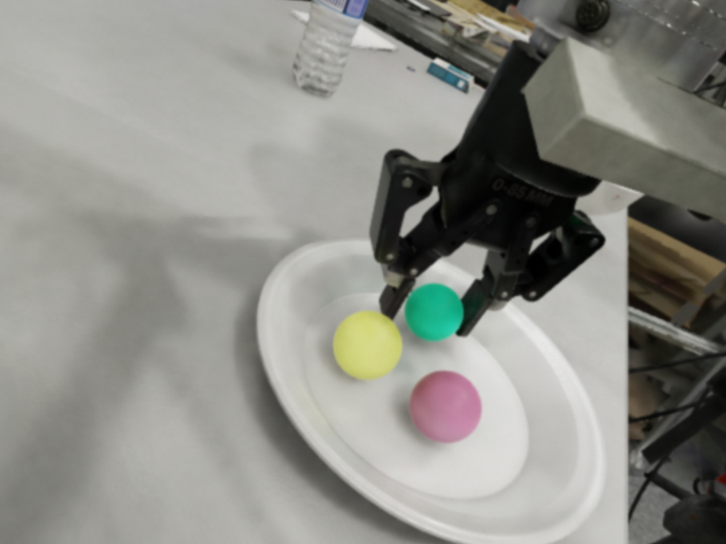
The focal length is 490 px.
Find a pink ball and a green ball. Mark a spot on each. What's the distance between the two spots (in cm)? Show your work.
Pink ball: at (446, 421), depth ≈ 25.5 cm
Green ball: at (425, 319), depth ≈ 32.1 cm
Difference across the image ≈ 5.0 cm
Depth difference = 32.1 − 25.5 = 6.6 cm
Straight-line distance = √(difference across the image² + depth difference²) = √(5.0² + 6.6²) = 8.3 cm
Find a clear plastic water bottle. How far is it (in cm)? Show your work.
Location: (340, 0)
Edge pixels: (306, 25), (352, 38)
Apparent size = √((352 − 306)² + (38 − 25)²) = 48 px
True size ≈ 5.7 cm
Distance from the camera = focal length × true size ÷ apparent size = 490 × 5.7 ÷ 48 = 58.2 cm
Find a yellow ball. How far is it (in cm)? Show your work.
Location: (369, 343)
Edge pixels: (367, 311), (367, 380)
Apparent size = 380 − 311 = 69 px
True size ≈ 3.9 cm
Distance from the camera = focal length × true size ÷ apparent size = 490 × 3.9 ÷ 69 = 27.7 cm
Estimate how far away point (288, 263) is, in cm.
30.5
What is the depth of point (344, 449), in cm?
22.4
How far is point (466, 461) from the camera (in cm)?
27.8
